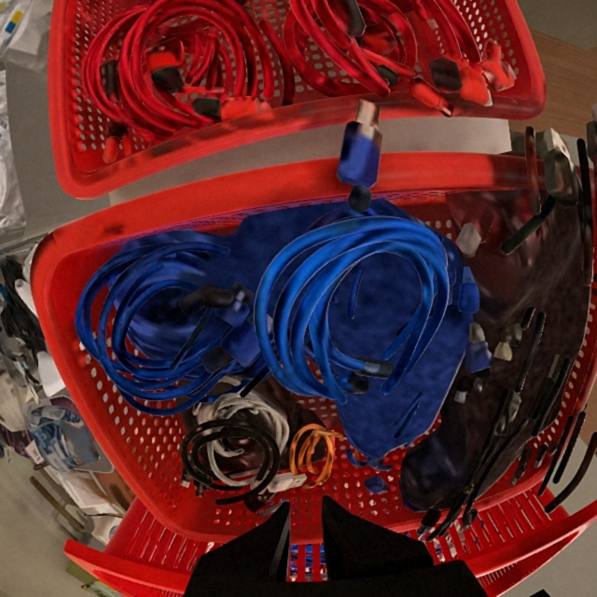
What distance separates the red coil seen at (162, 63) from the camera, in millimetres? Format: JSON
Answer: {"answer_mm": 83}
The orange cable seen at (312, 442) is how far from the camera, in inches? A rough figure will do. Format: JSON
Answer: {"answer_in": 6}
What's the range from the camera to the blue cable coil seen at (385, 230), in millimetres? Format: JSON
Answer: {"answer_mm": 65}
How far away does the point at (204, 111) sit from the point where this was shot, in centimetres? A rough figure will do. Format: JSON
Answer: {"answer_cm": 9}
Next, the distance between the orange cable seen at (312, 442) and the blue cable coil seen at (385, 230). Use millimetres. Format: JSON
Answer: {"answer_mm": 128}
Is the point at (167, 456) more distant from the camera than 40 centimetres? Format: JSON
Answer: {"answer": false}
